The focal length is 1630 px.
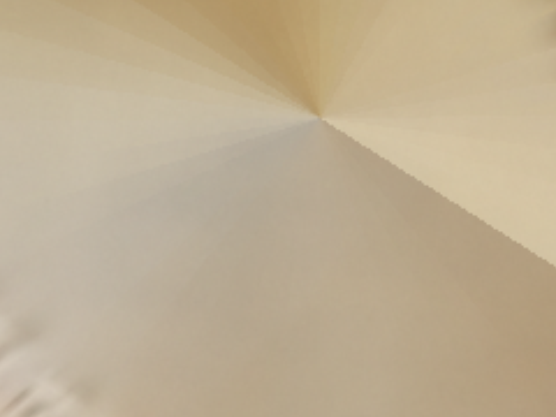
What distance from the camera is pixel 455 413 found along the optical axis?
0.132 meters

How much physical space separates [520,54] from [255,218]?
23 mm

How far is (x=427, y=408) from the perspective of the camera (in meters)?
0.132

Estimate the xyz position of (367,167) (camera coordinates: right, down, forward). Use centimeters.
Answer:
(0.7, -0.3, 12.0)

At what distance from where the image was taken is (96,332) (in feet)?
0.420

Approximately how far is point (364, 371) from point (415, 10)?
3.2cm

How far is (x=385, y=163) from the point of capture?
0.119 m

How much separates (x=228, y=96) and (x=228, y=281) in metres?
0.016

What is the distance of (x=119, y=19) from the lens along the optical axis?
11.4 centimetres

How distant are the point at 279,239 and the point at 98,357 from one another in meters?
0.018

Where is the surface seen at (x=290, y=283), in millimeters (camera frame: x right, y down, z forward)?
(1, 6, 125)

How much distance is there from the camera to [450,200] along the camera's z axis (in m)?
0.121

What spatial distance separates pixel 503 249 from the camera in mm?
123

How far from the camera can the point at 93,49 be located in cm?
11.5

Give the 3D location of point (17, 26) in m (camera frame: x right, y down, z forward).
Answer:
(-0.018, -0.013, 0.114)

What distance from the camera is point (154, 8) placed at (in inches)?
4.45
